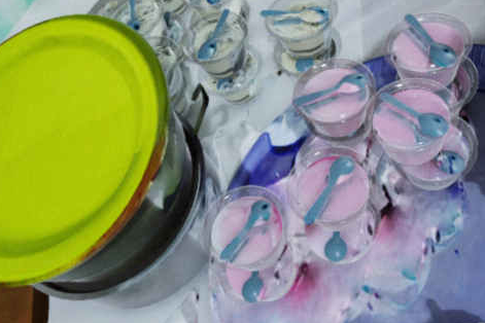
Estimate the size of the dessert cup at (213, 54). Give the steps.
Physical span: about 7.6 cm
Endpoints: (213, 12), (213, 78)
Apparent span = 78 - 12 = 66 px
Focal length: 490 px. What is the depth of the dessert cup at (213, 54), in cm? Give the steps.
Depth = focal length * physical span / apparent span = 490 * 7.6 / 66 = 56.4 cm
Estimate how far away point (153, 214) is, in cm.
41.7
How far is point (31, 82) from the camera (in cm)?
44.8
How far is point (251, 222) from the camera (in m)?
0.426
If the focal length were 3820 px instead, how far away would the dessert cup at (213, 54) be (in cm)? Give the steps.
Depth = focal length * physical span / apparent span = 3820 * 7.6 / 66 = 439.9 cm
